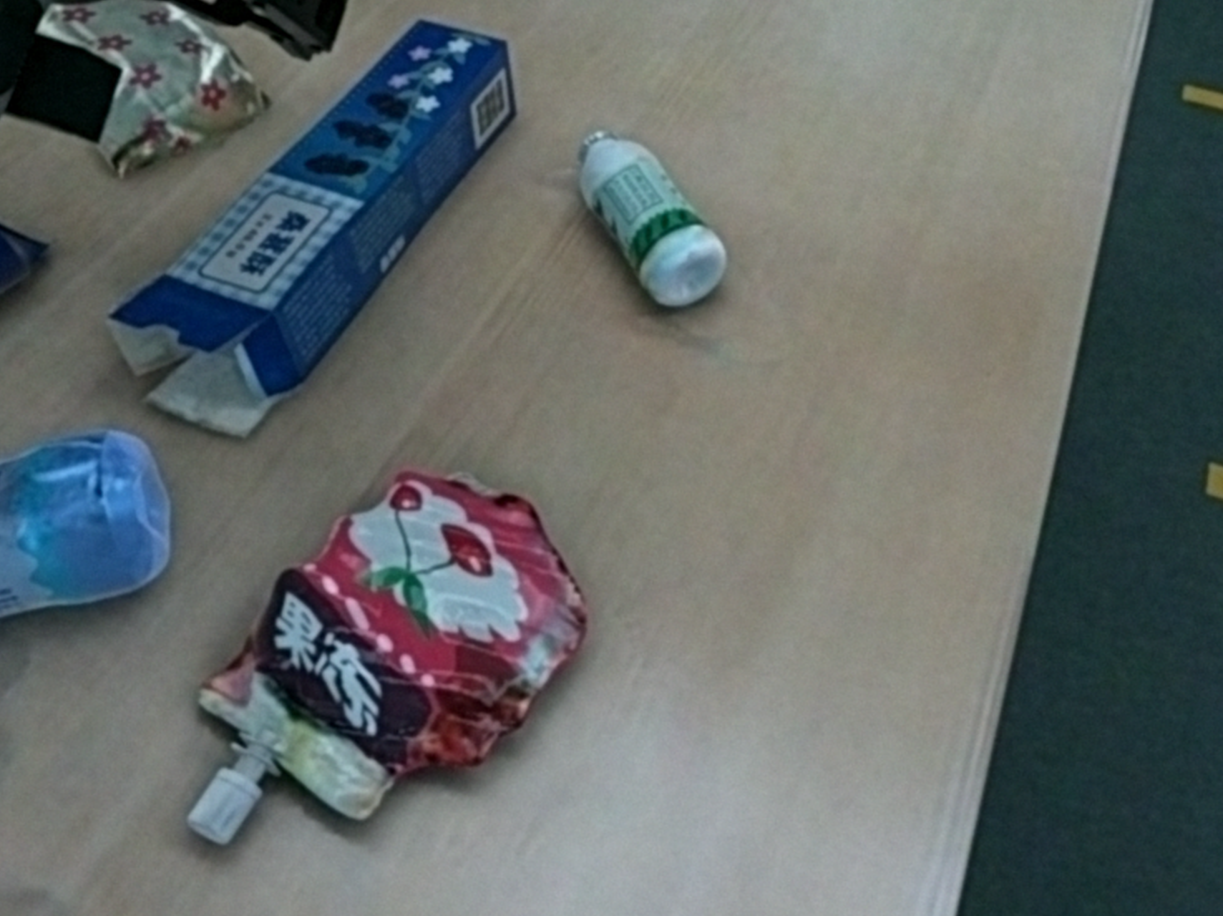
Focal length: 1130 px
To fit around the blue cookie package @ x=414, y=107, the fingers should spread 72 mm.
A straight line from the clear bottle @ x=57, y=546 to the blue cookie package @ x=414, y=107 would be 259 mm long.
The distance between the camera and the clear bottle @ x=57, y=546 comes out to 387 mm.
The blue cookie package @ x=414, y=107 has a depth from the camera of 554 mm.
